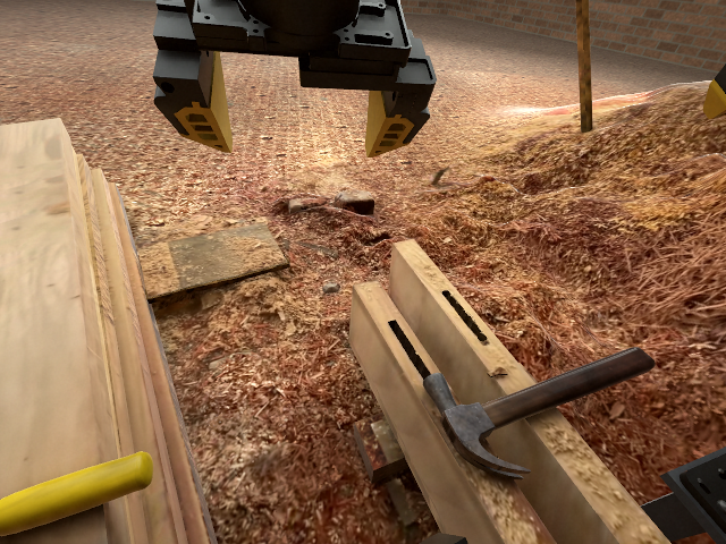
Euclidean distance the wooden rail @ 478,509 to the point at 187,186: 44.6 inches
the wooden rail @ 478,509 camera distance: 12.9 inches
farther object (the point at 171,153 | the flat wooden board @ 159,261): The point at 171,153
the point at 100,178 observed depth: 34.1 inches
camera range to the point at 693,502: 13.1 inches
